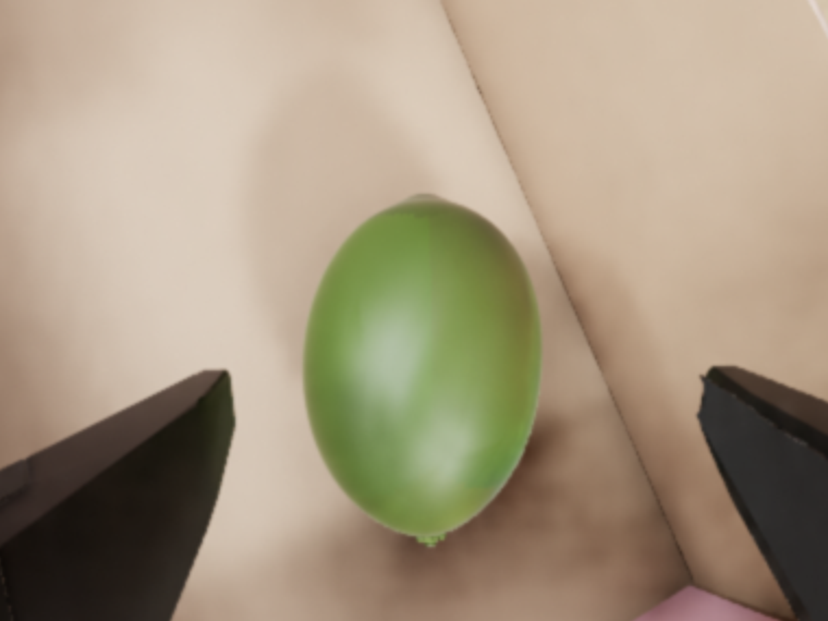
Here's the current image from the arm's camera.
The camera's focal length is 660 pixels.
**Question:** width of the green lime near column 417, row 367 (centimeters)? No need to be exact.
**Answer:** Probably around 6 cm.

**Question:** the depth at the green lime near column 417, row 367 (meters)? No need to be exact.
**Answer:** Somewhere near 0.13 m.

